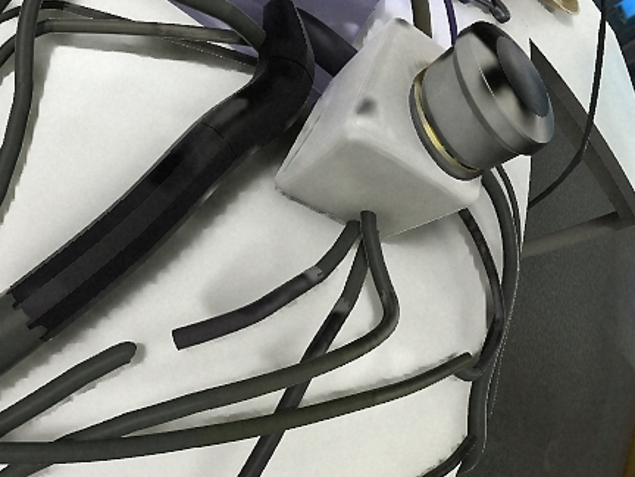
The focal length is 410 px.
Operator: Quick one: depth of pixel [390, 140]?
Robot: Around 12.1 centimetres.
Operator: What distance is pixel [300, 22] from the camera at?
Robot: Pixel [300, 22] sits about 15.2 centimetres away.
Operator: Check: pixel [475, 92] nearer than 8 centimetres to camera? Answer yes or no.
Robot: No
